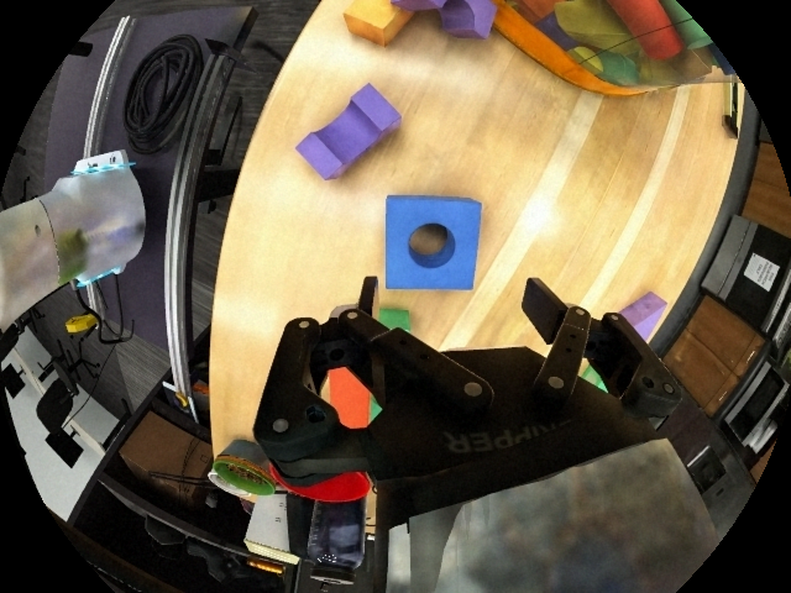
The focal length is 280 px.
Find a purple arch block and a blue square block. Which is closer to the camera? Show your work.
Purple arch block: at (324, 146), depth ≈ 18.4 cm
Blue square block: at (443, 272), depth ≈ 22.9 cm
Comparison: 18.4 < 22.9
Closer: purple arch block
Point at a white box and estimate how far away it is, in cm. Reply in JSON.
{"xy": [268, 520], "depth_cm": 40.3}
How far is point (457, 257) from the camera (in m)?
0.22
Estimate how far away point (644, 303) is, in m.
0.27
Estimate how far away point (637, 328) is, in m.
0.26
